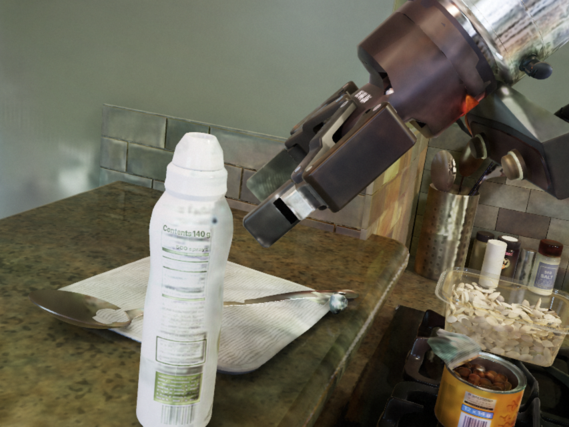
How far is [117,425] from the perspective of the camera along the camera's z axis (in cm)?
44.4

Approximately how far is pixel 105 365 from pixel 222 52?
535 millimetres

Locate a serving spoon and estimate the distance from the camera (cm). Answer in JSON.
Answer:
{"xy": [57, 305], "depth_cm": 55.9}

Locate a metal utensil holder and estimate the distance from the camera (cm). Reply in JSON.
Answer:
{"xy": [441, 241], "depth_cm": 124.5}

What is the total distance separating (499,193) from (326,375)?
88.0cm

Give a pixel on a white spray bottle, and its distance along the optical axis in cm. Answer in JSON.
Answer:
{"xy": [183, 232], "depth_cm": 38.8}

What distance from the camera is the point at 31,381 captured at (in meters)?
0.481

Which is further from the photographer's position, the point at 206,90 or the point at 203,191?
the point at 206,90

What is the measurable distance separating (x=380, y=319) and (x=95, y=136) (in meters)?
0.546

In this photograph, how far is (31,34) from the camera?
1021mm

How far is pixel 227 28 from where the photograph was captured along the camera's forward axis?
904 millimetres

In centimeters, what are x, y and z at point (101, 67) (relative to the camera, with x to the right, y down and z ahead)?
(-27.9, -22.4, 98.9)

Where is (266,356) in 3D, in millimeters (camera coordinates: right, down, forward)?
(-15, 119, 539)

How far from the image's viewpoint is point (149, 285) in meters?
0.415

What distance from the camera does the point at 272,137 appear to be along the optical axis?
910 millimetres

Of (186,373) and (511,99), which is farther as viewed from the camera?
(186,373)

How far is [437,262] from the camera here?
1257 millimetres

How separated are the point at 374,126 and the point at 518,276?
1.056m

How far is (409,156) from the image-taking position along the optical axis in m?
1.089

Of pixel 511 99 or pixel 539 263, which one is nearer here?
pixel 511 99
